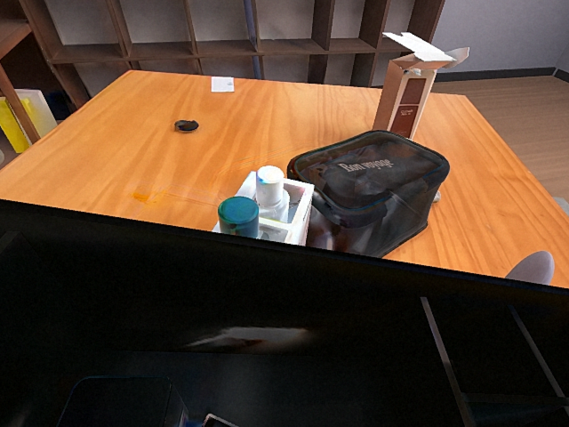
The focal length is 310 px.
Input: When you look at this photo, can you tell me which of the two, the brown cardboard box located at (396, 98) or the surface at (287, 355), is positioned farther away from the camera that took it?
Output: The brown cardboard box located at (396, 98)
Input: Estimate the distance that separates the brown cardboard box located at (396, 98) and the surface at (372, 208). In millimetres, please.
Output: 283 millimeters
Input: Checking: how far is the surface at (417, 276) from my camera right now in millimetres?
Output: 91 millimeters
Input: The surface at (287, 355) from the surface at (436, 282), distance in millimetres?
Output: 68 millimeters
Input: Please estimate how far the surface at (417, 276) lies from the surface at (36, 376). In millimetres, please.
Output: 111 millimeters
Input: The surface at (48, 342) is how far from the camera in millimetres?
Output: 92 millimeters
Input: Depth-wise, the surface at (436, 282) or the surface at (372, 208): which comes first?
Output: The surface at (436, 282)
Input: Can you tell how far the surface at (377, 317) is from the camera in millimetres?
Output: 107 millimeters
